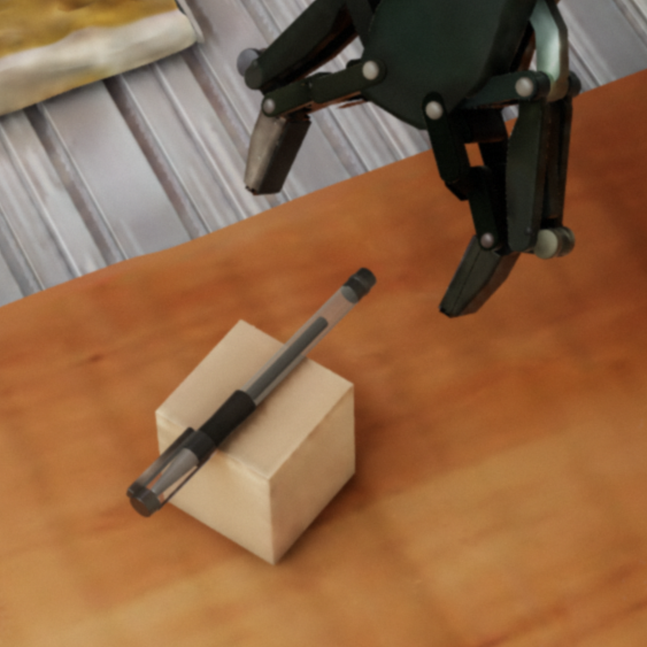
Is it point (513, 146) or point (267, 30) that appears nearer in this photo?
point (513, 146)

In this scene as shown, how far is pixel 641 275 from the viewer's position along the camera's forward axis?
1.388 m

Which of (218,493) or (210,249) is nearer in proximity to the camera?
(218,493)

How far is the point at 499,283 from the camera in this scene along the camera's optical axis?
1.263m

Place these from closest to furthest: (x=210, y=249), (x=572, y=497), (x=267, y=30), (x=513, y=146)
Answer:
(x=513, y=146), (x=572, y=497), (x=210, y=249), (x=267, y=30)

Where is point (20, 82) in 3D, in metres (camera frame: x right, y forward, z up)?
(-0.140, 1.442, 0.111)

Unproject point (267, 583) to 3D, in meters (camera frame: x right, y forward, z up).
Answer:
(-0.023, 1.293, -0.108)

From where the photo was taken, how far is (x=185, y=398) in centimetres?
127.2

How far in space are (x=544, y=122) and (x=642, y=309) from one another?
0.173 metres

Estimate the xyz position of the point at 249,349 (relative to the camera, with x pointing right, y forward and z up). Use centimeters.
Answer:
(-3.0, 128.7, -1.1)

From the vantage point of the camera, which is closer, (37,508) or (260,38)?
(37,508)

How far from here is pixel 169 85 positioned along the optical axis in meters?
1.464

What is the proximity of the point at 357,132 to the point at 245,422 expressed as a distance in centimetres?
22.6

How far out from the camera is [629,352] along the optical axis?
4.469 feet

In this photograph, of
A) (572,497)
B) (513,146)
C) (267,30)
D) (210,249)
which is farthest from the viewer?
(267,30)

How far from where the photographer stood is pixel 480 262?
125.2 cm

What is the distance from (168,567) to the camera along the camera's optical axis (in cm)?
129.9

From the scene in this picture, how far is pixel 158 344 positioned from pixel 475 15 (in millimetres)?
235

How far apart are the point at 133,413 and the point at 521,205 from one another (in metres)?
0.213

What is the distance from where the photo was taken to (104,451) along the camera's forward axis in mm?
1336

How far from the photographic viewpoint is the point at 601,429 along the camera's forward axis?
52.65 inches

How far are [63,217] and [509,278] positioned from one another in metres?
0.204

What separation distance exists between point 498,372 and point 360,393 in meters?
0.061
